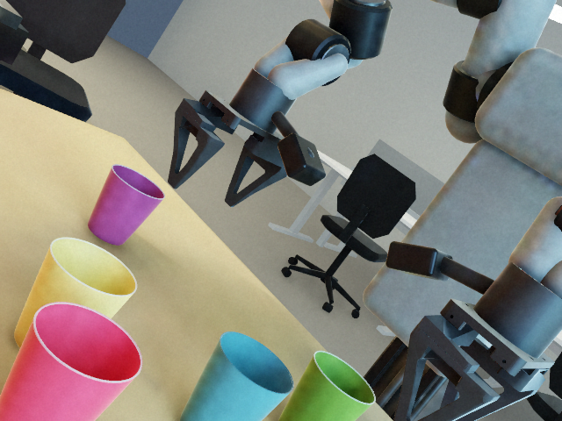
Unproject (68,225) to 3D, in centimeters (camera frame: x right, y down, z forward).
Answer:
(-26.5, 1.9, 73.1)

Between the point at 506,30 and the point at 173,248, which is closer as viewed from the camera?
the point at 506,30

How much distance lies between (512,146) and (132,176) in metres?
0.49

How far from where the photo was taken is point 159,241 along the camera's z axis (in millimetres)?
875

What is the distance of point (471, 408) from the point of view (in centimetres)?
38.1

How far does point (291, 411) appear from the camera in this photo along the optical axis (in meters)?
0.60

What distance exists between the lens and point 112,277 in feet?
1.71

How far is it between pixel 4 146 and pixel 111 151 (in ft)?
1.03

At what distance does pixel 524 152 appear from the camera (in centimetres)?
71.6

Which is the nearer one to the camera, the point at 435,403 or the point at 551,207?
the point at 551,207

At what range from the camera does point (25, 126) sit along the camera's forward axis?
0.96 m

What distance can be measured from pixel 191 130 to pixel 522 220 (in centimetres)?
41.6

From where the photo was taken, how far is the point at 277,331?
0.85 meters

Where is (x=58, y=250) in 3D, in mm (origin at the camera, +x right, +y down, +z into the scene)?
(-188, 34, 497)

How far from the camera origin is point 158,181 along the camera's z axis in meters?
1.15

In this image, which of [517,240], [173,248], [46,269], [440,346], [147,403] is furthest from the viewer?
[173,248]

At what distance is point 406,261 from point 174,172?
265mm
